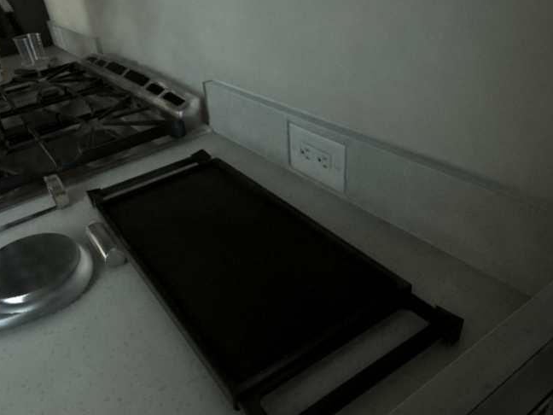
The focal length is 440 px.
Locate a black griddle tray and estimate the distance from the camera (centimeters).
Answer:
(268, 254), 53.2 centimeters

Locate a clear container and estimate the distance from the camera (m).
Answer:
[34,48], 1.568 m

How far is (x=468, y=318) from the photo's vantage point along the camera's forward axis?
46.8 centimetres

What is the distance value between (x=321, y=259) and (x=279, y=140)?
0.287m

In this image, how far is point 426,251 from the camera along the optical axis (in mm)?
559

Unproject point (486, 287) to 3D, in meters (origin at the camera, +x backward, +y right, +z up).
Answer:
(-0.504, 0.225, -0.086)

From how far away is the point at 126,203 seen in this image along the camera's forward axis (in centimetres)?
65.2

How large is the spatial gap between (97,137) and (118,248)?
0.451 m

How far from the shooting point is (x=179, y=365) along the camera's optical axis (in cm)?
43.1

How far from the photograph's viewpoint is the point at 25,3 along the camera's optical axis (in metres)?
1.786

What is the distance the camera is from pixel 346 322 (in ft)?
1.404

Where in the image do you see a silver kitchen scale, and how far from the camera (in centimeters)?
(20, 287), 48.6 centimeters

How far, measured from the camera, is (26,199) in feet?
2.384

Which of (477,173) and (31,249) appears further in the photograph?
(31,249)

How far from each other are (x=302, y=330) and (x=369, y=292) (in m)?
0.087

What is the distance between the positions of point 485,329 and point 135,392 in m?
0.346

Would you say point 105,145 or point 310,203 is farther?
point 105,145

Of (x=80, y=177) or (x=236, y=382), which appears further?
(x=80, y=177)

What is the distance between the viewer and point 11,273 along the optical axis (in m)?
0.508

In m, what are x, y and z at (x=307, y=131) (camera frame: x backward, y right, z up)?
(-0.673, 0.045, 0.115)
